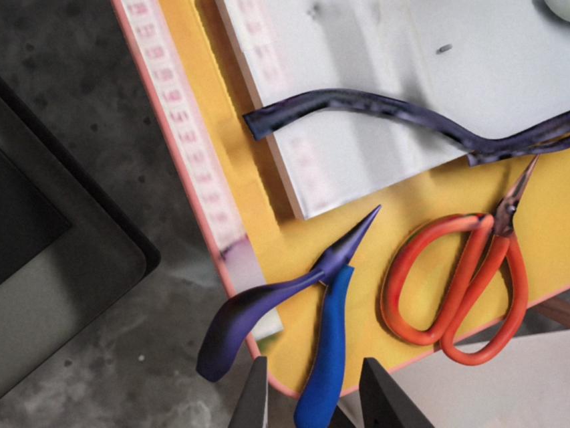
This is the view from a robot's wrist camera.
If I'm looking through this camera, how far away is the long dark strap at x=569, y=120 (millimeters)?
roughly 182mm
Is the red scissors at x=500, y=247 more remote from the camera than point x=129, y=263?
no
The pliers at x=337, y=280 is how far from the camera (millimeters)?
roughly 173mm
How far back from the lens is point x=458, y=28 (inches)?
roughly 6.7in
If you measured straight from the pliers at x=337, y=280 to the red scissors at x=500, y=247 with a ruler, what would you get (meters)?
roughly 0.092m
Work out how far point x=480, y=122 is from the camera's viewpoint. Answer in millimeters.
roughly 175mm
